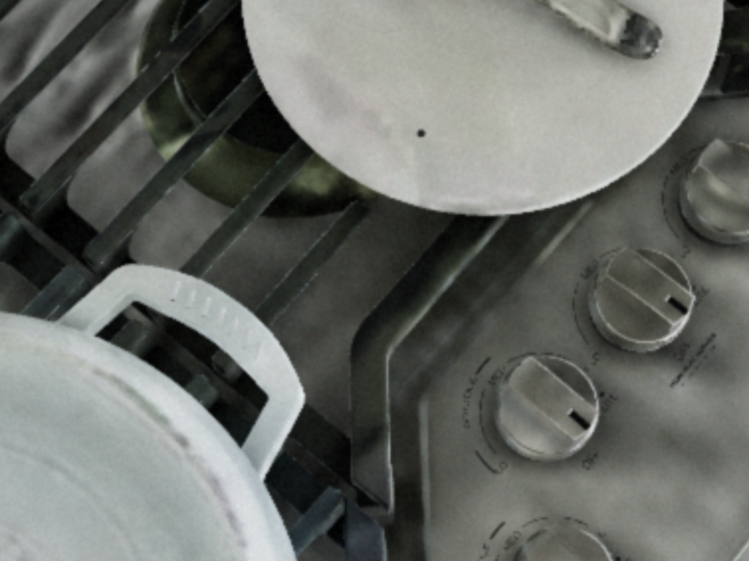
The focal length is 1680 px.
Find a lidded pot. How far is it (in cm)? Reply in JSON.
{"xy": [125, 286], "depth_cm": 57.1}
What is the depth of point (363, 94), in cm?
69.1
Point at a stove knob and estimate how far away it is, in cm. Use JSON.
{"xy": [528, 399], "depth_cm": 66.6}
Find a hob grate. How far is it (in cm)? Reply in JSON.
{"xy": [28, 260], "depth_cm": 70.4}
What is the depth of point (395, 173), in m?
0.684
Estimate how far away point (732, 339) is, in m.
0.721
